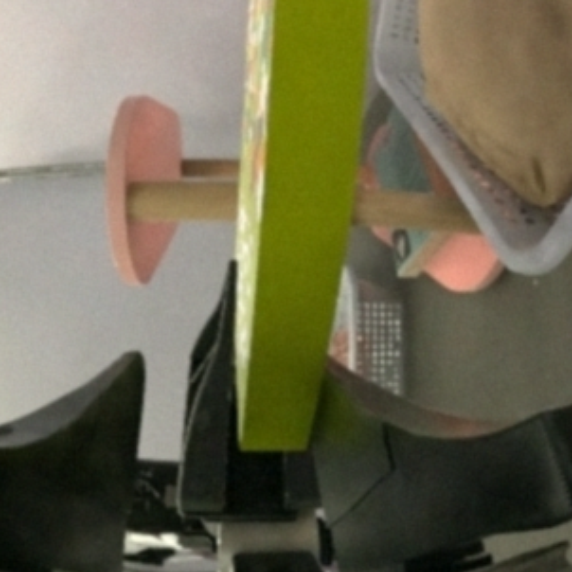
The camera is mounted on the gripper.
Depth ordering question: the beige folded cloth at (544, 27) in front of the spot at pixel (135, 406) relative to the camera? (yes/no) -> no
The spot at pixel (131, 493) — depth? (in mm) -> roughly 109 millimetres
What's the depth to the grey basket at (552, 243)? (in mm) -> roughly 181 millimetres
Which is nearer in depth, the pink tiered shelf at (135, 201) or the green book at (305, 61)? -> the green book
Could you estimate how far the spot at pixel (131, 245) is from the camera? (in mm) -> roughly 298 millimetres
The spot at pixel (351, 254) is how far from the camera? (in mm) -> roughly 863 millimetres
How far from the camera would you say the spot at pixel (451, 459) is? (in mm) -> roughly 53 millimetres
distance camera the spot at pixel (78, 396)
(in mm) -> roughly 87 millimetres
